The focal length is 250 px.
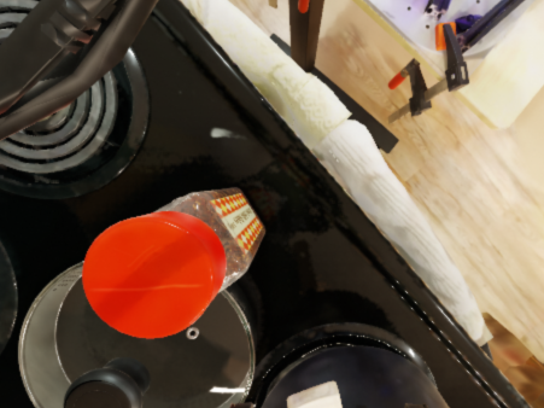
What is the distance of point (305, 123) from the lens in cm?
32.9

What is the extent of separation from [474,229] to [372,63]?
923 mm

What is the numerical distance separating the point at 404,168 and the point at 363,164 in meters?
0.949

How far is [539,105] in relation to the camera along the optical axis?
1006 mm

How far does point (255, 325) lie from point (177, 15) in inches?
11.82

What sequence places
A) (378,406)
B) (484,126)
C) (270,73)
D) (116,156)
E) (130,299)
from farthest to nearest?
(484,126) → (270,73) → (116,156) → (378,406) → (130,299)

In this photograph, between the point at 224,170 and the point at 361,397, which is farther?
the point at 224,170

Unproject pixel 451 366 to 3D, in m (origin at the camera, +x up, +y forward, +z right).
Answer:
(-0.189, 0.258, 0.209)

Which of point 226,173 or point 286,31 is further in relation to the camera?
point 286,31

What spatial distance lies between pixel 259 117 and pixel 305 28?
0.614m

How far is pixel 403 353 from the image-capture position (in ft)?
0.841

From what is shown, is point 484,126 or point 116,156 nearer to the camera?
point 116,156

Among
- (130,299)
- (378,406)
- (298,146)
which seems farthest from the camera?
(298,146)

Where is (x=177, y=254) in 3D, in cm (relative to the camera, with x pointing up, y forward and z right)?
(-2.2, 11.9, -3.9)

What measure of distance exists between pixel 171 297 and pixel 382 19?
1.600 feet

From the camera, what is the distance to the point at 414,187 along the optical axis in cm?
110.0

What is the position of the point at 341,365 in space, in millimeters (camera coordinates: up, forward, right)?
(-145, 217, 64)

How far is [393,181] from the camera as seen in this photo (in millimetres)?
306

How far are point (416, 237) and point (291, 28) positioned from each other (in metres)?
0.747

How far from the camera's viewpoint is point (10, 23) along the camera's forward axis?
26.2 cm

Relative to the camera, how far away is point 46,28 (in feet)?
0.168

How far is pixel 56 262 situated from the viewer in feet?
0.946

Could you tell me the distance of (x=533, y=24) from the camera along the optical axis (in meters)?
0.366
